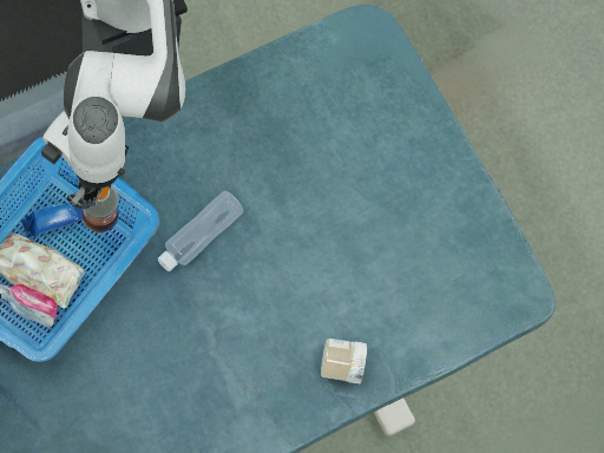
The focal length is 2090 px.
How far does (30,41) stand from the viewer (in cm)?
442.3

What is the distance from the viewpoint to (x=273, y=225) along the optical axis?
3.764m

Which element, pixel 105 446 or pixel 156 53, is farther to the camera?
pixel 105 446

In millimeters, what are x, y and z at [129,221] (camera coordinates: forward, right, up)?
(3711, -307, 9)

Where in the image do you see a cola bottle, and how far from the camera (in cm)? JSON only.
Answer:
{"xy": [110, 215], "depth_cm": 352.3}

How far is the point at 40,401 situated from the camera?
362.5cm

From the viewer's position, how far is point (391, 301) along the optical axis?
3742mm

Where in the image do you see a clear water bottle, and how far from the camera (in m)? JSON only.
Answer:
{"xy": [212, 222], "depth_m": 3.702}

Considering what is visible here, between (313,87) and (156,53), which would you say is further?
(313,87)

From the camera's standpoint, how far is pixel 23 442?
359.9 cm

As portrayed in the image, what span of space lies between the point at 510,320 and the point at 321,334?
0.343 m

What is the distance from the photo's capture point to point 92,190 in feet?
11.102

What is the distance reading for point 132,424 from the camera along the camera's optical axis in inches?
142.84

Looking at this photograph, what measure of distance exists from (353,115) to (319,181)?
0.145m

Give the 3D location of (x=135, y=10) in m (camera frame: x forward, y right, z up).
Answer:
(3.774, -0.301, 0.391)

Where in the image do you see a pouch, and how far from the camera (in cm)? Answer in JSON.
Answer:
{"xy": [43, 307], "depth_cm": 360.1}

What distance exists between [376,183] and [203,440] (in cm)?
57.3

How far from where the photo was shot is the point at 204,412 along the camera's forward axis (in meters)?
3.647

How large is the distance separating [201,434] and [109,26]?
2.544 ft

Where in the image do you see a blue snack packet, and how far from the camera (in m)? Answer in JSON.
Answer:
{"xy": [64, 210], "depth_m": 3.691}
